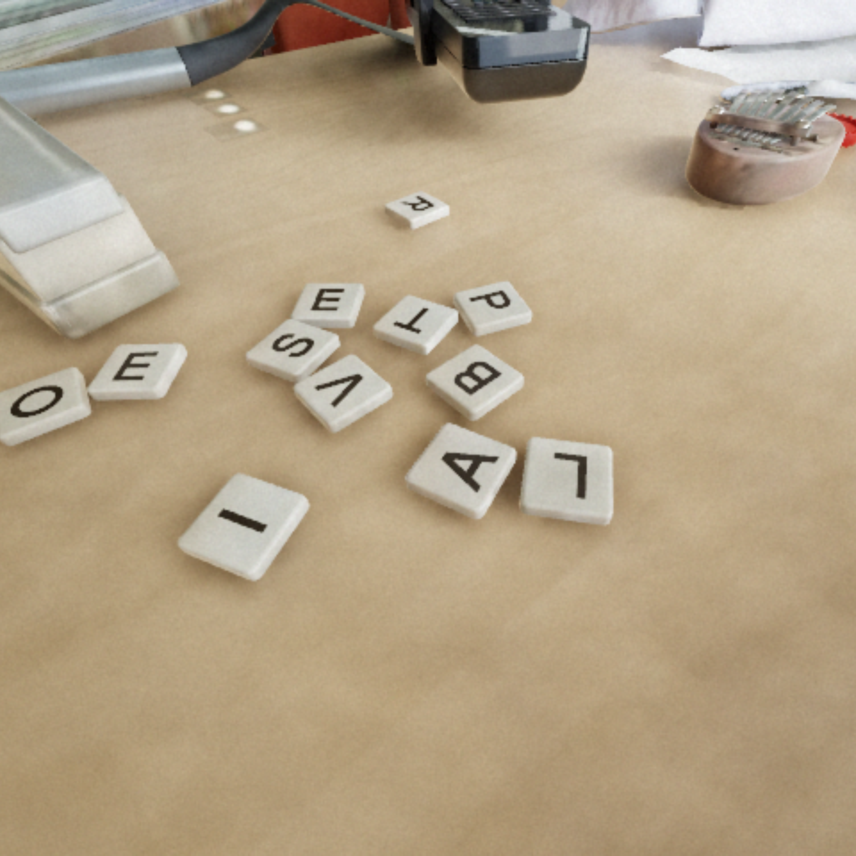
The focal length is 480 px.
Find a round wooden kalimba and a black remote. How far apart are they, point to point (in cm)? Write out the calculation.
Round wooden kalimba: at (758, 147), depth ~ 17.9 cm
Black remote: at (541, 50), depth ~ 19.6 cm
Offset in the image plane ~ 9.3 cm
Depth offset = 19.6 - 17.9 = 1.7 cm
Distance = sqrt(offset in the image plane**2 + depth offset**2) = sqrt(9.3**2 + 1.7**2) = 9.5 cm
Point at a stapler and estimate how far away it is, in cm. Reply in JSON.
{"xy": [38, 223], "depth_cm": 12.4}
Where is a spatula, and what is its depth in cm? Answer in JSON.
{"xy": [138, 81], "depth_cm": 28.3}
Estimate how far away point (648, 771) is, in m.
0.07
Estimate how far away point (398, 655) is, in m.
0.09
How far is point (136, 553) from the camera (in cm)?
9.9
